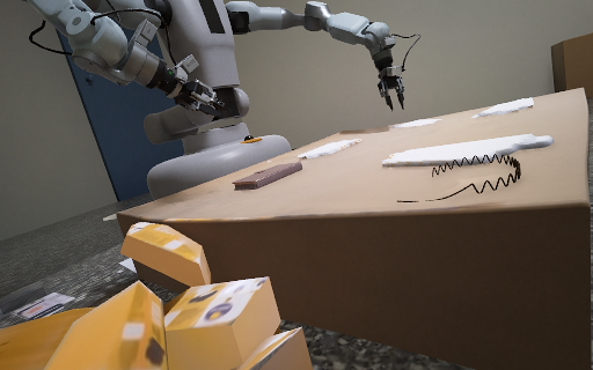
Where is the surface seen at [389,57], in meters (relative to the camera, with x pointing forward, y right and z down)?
(1.229, 0.351, -0.482)

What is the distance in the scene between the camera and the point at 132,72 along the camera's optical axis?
65.2 cm

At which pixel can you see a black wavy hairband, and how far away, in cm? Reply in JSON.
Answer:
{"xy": [514, 162], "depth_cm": 36.7}

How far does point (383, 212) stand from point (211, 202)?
16.85 inches

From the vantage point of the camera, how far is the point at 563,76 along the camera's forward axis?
2340 mm

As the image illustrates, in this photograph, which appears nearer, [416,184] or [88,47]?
[416,184]

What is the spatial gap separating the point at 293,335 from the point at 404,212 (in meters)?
0.157

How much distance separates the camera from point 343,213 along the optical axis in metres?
0.367

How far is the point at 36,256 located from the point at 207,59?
3.688 ft

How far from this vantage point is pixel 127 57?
66.0cm

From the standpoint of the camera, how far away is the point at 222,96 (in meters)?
1.248

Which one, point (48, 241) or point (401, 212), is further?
point (48, 241)

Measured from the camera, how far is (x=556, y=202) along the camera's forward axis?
0.786 feet

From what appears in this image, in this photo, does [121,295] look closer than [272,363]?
No

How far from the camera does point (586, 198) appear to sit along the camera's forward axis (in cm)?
23.6

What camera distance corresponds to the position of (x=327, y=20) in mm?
1386

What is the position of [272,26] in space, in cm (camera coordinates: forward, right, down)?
(141.2, -10.3, -69.0)

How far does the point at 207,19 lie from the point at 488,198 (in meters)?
1.174
